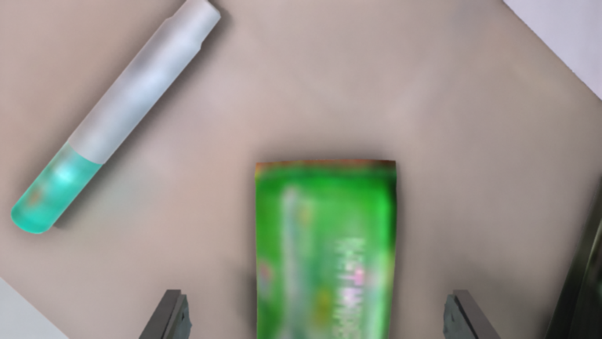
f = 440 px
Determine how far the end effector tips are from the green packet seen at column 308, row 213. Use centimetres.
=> 3.4cm from the fingertips.
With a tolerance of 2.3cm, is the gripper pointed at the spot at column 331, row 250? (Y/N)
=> Y
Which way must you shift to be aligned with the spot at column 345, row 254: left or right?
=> Right!
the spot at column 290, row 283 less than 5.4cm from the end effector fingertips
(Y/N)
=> Y
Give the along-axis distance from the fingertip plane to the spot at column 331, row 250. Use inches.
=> 0.9in from the fingertips.
